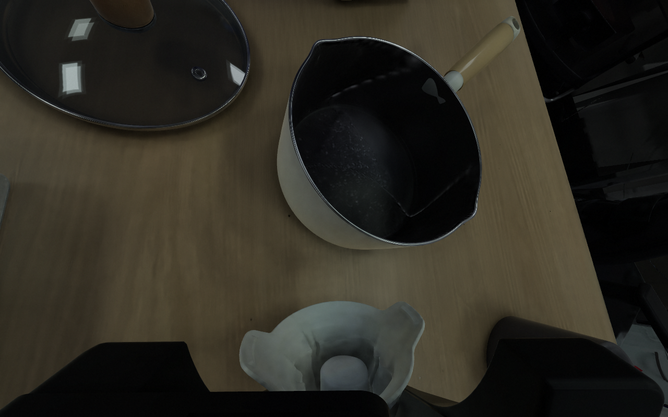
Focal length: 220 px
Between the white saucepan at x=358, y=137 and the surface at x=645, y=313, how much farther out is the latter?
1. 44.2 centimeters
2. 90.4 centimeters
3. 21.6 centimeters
1. 44.2 centimeters
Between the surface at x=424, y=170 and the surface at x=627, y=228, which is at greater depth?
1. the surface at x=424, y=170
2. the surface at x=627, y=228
2. the surface at x=627, y=228
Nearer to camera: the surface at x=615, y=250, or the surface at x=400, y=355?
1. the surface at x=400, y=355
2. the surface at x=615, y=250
1. the surface at x=400, y=355
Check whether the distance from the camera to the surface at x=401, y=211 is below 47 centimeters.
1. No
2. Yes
2. Yes
